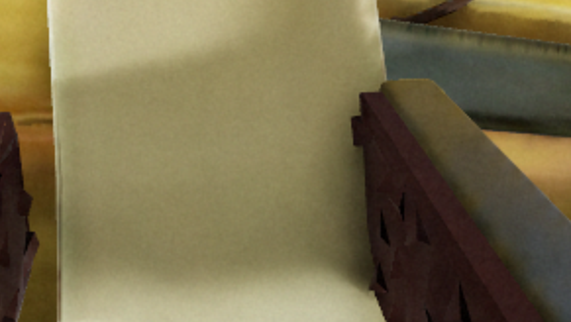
the small pale block near (183, 297) distance to camera:
0.068 metres
deeper object, the surface at (226, 236) vs the surface at (485, 75):
The surface at (485, 75)
depth reading for the surface at (499, 110):
0.243 metres
3D distance between the surface at (405, 46) and the small pale block near (183, 297):
0.180 metres
estimated depth of the surface at (258, 132):
0.071 metres
depth reading for the surface at (405, 46):
0.235 metres
